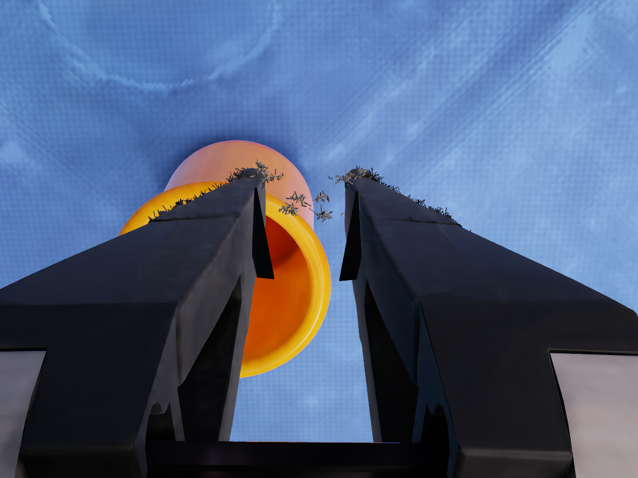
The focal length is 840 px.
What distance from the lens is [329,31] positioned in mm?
260

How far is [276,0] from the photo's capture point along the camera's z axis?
25.7 cm

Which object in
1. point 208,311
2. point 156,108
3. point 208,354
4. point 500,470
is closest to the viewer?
point 500,470

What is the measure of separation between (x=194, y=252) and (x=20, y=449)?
4.2 cm

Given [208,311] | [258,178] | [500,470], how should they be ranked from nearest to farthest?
[500,470] → [208,311] → [258,178]

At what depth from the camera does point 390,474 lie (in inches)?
3.58

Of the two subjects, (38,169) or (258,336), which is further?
(38,169)

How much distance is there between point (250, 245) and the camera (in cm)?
15.0

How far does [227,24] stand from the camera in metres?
0.260

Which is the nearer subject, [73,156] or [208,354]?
[208,354]

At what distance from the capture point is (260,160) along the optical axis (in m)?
0.251

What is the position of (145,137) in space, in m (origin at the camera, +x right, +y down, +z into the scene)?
(-0.057, -0.033, 0.275)

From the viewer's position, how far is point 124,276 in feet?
0.344

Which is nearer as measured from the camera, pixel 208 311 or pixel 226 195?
pixel 208 311

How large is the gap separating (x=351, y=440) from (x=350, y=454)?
0.789 feet

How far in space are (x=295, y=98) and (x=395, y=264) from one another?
169 millimetres

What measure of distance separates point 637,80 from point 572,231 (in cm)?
5.4

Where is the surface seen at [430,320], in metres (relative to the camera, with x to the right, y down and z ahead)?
(0.012, 0.009, 0.092)

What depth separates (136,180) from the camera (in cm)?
28.1

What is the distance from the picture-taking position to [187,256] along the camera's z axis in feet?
0.370

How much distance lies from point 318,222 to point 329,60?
55 millimetres

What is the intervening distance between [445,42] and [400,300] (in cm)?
17.4

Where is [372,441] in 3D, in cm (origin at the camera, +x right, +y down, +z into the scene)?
(2.1, 7.9, 32.4)
